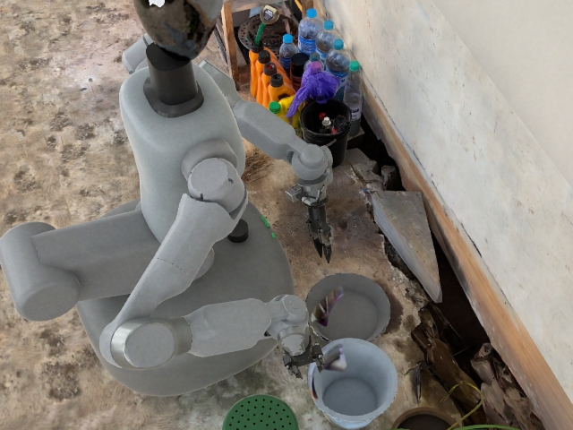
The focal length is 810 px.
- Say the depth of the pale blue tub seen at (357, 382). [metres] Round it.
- That's 2.2 metres.
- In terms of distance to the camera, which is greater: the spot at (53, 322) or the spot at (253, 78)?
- The spot at (253, 78), I'd say.
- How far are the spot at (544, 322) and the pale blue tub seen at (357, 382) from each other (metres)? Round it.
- My estimate is 0.6 metres.
